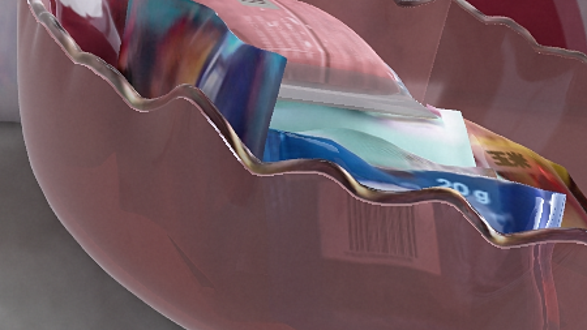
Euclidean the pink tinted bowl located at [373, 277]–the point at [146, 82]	10 centimetres
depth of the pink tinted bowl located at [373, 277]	26 centimetres
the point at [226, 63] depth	28 centimetres
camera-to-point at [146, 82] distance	32 centimetres
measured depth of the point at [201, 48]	29 centimetres
